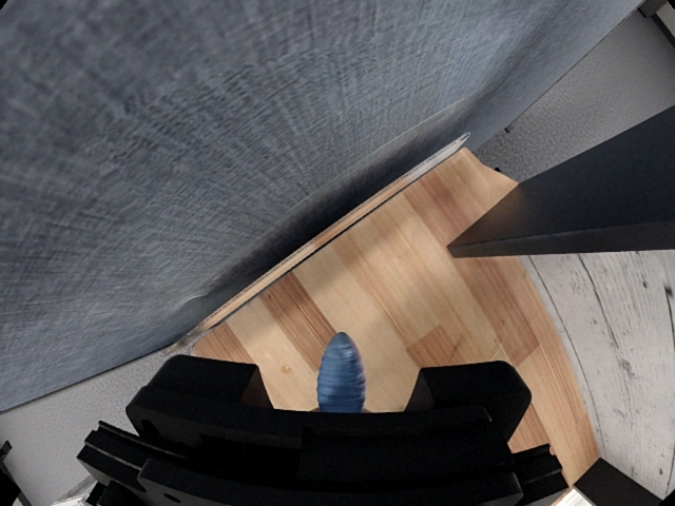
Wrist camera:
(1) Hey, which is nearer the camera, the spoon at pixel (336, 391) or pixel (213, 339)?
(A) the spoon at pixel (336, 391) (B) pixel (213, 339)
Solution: A
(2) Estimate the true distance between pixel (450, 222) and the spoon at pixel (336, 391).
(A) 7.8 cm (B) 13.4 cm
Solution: B
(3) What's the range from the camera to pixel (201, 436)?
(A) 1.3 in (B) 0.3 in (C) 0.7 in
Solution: A
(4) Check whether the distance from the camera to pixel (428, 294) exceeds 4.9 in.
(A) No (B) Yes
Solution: B
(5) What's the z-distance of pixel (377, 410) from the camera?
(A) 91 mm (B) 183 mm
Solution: B
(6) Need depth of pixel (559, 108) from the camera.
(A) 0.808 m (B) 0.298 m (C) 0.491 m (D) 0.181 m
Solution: A
